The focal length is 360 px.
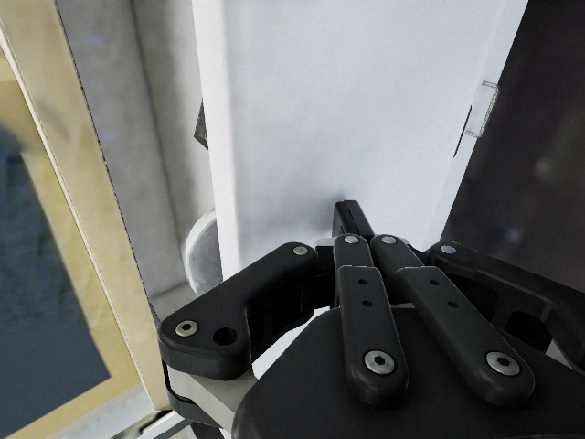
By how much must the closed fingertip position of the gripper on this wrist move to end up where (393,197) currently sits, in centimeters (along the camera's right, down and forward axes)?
(3.2, -1.2, 3.0)

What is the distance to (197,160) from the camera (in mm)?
485

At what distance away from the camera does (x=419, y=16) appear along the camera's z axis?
0.470ft

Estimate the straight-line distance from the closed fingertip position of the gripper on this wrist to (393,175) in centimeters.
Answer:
4.1

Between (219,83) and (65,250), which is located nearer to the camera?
(219,83)

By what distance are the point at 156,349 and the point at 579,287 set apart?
3.081 feet

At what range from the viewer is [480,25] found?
6.78 inches

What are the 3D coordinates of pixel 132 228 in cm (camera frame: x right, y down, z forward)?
(-29.9, 1.6, 65.0)

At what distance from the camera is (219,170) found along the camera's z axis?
131 mm

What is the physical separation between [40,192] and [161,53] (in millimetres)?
228

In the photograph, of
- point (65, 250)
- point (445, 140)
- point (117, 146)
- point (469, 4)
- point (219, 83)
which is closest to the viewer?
point (219, 83)

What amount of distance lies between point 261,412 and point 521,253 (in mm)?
1066

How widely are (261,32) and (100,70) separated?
0.496 m

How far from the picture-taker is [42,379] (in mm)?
480

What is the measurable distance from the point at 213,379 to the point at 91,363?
1.817ft

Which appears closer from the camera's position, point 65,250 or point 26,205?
point 26,205

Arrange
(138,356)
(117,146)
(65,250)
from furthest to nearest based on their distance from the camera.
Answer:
(117,146), (138,356), (65,250)

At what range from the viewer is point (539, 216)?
2.922 feet

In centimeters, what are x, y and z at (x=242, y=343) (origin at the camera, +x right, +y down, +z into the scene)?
(-1.2, 2.9, 8.3)

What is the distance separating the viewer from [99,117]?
1.715ft

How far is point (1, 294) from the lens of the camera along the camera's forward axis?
39.8 centimetres

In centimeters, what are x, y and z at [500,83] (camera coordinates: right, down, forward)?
(47.4, -31.1, 85.4)

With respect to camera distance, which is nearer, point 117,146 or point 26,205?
point 26,205

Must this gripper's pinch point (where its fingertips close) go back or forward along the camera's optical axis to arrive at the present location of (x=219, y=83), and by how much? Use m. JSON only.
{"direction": "back", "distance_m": 0.065}

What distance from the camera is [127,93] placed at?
0.532m

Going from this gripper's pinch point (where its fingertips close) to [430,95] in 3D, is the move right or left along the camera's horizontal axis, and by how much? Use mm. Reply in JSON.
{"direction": "right", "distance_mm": 41}

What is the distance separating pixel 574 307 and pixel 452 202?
0.887 metres
